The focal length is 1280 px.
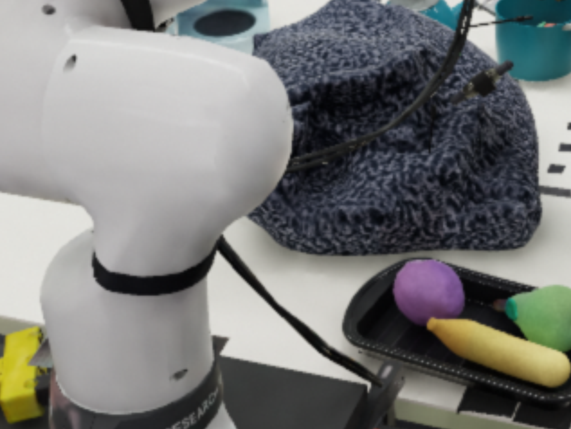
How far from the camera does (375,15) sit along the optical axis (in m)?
1.537

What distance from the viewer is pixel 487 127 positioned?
1.374m

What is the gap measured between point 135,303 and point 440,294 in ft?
1.557

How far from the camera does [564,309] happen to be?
116.2 cm

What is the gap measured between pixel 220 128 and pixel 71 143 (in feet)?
0.299

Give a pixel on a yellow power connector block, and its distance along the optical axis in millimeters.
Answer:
[2,374], 1146 millimeters

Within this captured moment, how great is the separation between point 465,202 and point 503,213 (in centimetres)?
4.2

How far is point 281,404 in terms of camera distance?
1.053m

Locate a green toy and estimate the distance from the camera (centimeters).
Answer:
[559, 318], 116.0 centimeters

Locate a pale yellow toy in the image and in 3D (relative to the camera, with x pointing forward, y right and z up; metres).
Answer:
(490, 355), at (1.164, 0.187, -0.129)

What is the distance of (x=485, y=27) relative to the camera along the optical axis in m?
1.800

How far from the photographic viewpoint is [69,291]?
2.653ft

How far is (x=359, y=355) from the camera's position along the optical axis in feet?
4.001

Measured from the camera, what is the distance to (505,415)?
1.134 meters

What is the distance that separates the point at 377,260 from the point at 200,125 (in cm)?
66.4

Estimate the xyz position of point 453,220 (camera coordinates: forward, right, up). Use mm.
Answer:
(1335, 174, -7)

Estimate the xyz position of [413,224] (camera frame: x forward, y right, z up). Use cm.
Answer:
(132.5, 13.2, -1.0)
